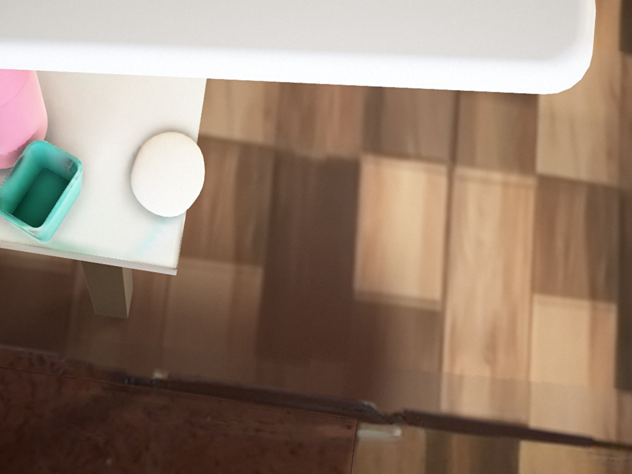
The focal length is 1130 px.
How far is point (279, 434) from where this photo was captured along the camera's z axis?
1373 mm

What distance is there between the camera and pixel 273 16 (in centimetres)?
26.7

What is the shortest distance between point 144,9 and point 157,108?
378 millimetres

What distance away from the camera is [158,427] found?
1.354 metres

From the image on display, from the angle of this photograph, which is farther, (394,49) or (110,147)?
(110,147)

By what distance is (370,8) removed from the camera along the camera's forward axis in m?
0.262

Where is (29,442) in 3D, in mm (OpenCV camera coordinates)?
(-337, 241, 1329)

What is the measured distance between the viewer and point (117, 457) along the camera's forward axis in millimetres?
1340

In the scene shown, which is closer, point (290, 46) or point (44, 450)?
point (290, 46)

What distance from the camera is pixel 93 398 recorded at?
53.17 inches

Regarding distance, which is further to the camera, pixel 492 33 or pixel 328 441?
pixel 328 441

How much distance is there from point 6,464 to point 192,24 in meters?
1.145

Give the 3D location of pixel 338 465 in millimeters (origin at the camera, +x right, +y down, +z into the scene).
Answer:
(27, 278, 1375)

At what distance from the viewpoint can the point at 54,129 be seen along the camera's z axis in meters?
0.637

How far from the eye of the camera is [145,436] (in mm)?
1350

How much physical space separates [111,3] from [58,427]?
3.698 feet
